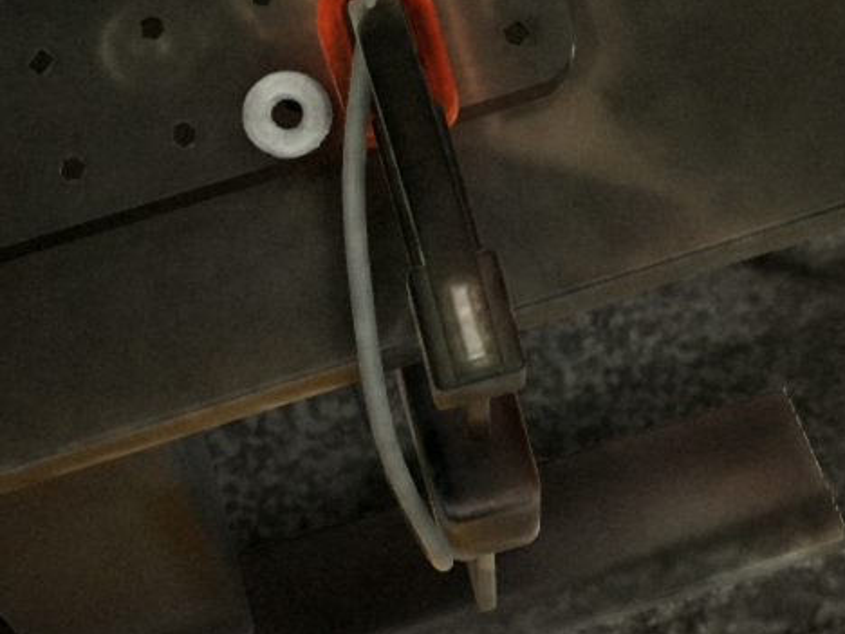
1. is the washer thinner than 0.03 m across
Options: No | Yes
Yes
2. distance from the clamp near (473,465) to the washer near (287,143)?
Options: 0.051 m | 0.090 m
0.090 m
